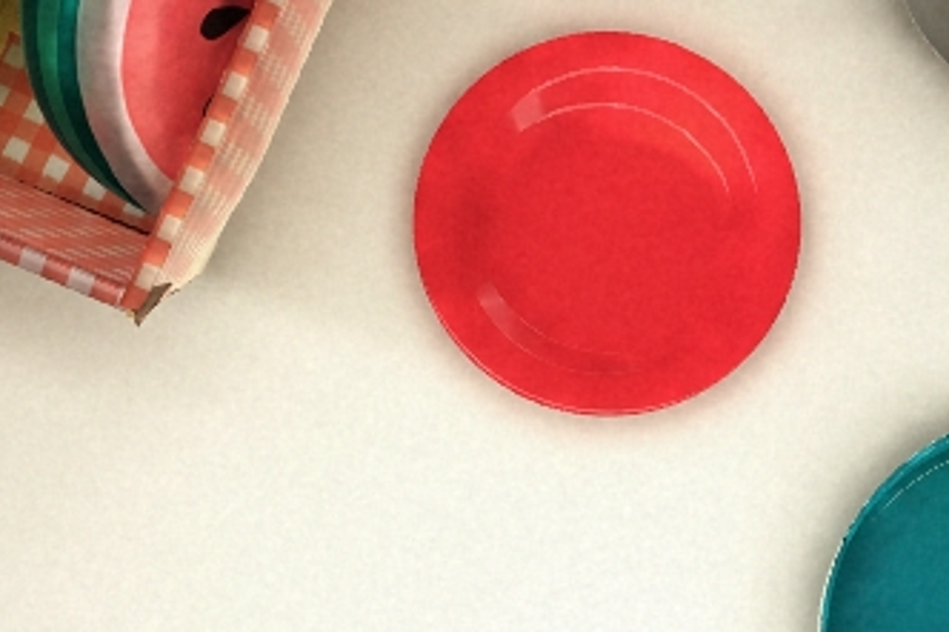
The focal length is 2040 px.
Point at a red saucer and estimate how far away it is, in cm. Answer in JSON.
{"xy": [638, 233], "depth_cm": 51.3}
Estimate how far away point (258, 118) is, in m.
0.441
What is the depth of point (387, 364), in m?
0.512
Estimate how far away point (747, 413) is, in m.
0.513
